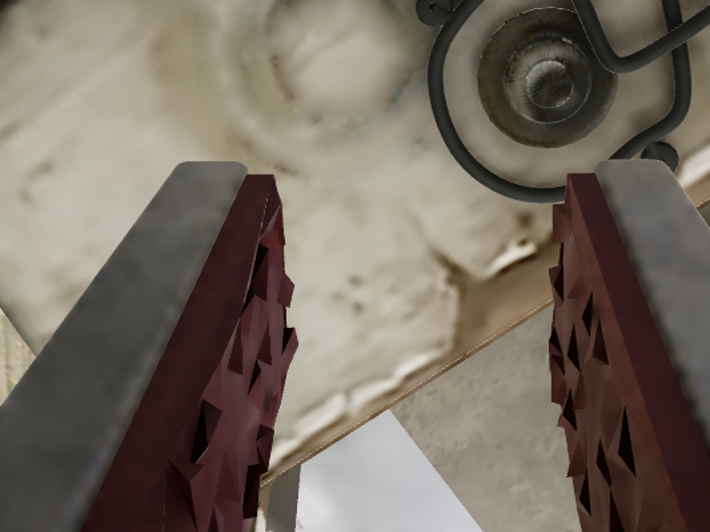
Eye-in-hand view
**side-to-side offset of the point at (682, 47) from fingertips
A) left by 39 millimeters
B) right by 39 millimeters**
B)

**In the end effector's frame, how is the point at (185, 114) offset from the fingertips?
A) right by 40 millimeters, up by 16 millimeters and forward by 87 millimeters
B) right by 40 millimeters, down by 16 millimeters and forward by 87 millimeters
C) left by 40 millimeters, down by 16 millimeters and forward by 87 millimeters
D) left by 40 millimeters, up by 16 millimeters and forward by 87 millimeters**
C)

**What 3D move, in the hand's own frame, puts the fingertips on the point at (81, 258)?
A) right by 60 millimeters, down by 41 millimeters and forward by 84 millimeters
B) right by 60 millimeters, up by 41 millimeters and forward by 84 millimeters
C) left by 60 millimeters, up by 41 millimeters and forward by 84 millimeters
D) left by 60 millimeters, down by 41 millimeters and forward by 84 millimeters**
D)

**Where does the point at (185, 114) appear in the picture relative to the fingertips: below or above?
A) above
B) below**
A)

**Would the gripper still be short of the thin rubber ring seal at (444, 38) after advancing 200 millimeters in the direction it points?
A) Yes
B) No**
B)

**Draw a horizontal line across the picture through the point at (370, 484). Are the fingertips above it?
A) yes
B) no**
A)

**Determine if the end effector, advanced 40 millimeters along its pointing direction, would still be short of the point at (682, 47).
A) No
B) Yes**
B)

